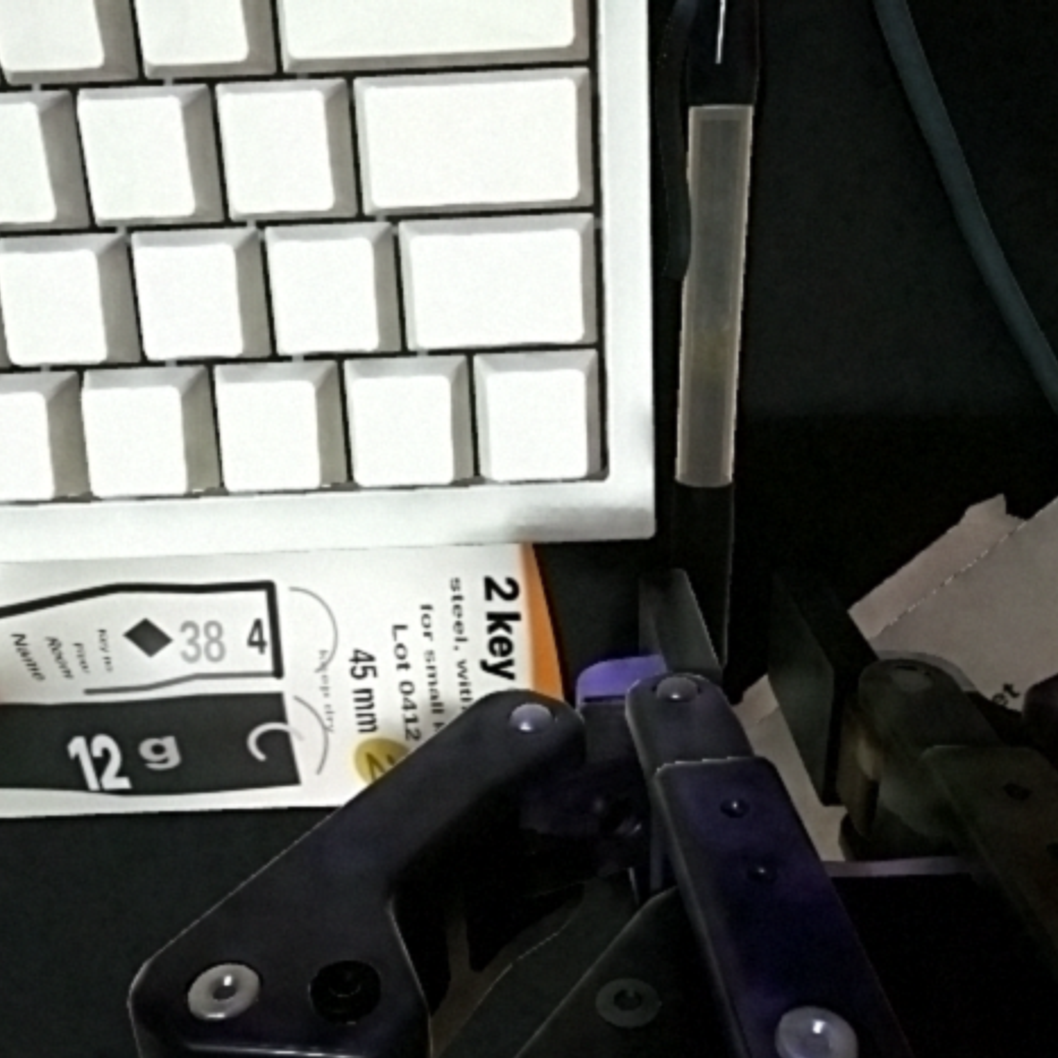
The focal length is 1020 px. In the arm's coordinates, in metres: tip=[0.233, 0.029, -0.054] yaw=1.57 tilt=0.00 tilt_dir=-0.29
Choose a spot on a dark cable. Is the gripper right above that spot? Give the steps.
Dark cable: pixel (1054, 377)
Going straight down, the gripper lands at: (709, 586)
Gap right in the image ≈ 0.060 m
Gap up in the image ≈ 0.035 m
Image right, in the arm's axes = (cos(yaw), sin(yaw)) = (cos(1.57), sin(1.57)) = (0.001, 1.000)
Image up, in the arm's axes = (-sin(yaw), cos(yaw)) = (-1.000, 0.001)
Move = gap right × image right + gap up × image up = 0.060 × (0.001, 1.000) + 0.035 × (-1.000, 0.001) = (-0.035, 0.060) m
Goal = tip + move = (0.233, 0.029) + (-0.035, 0.060) = (0.198, 0.089) m
Distance to move = √((-0.035)² + 0.060²) = 0.069 m
Lined up (within 0.02 m)? 0.069 ≥ 0.02, so no
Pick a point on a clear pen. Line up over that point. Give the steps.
Clear pen: pixel (721, 130)
Going straight down, the gripper lands at: (709, 586)
Gap right in the image ≈ -0.001 m
Gap up in the image ≈ 0.077 m
Image right, in the arm's axes = (cos(yaw), sin(yaw)) = (cos(1.57), sin(1.57)) = (0.001, 1.000)
Image up, in the arm's axes = (-sin(yaw), cos(yaw)) = (-1.000, 0.001)
Move = gap right × image right + gap up × image up = -0.001 × (0.001, 1.000) + 0.077 × (-1.000, 0.001) = (-0.077, -0.001) m
Goal = tip + move = (0.233, 0.029) + (-0.077, -0.001) = (0.156, 0.028) m
Distance to move = √((-0.077)² + (-0.001)²) = 0.077 m
Already lined up (within 0.02 m)? 0.077 ≥ 0.02, so no
